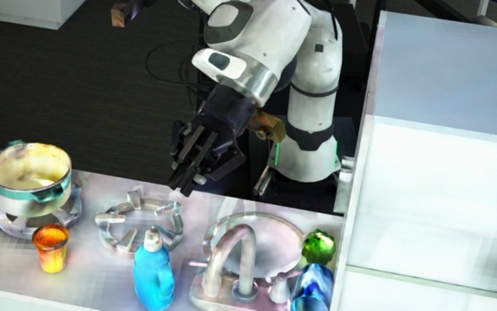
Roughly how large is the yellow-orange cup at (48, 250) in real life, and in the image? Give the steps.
Physical span ≈ 6.9 cm
Endpoints: (45, 271), (52, 224)
Span in pixels = sqrt((52 - 45)^2 + (271 - 224)^2) = 48 px
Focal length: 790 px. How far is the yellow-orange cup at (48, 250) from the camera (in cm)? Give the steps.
Distance = focal length * physical span / span in pixels = 790 * 6.9 / 48 = 113.6 cm
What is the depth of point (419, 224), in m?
0.936
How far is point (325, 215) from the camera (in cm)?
131.6
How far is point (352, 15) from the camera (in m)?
2.674
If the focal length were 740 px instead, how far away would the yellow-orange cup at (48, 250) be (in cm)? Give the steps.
Distance = focal length * physical span / span in pixels = 740 * 6.9 / 48 = 106.4 cm
